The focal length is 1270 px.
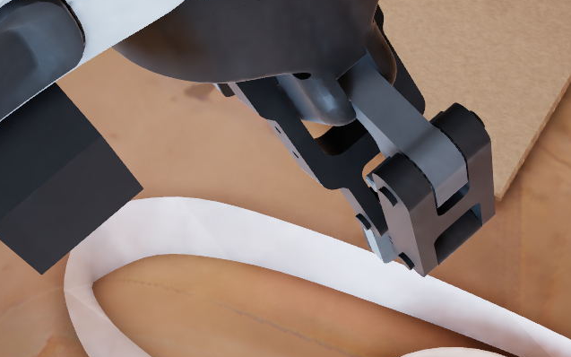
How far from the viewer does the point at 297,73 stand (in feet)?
0.912

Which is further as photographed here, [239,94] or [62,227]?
[239,94]

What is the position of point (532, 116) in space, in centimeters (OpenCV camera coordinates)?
(10.6, -2.7, 54.3)

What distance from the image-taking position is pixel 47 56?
212 mm

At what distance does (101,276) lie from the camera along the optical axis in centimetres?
51.0

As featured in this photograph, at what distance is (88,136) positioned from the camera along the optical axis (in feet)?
0.715

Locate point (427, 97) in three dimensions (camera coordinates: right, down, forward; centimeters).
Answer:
(6.1, -3.5, 54.9)

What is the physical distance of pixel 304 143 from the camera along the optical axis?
1.013 feet

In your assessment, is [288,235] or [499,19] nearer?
[288,235]

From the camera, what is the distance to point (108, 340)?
48.7cm

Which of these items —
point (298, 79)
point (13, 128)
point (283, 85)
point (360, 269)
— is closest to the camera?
point (13, 128)

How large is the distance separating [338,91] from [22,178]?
86 mm

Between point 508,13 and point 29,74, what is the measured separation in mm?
393

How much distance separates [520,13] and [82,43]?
39.1 centimetres

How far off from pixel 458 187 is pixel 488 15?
11.95 inches

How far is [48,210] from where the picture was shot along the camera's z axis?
0.732ft

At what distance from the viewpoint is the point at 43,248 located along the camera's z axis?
23.1cm
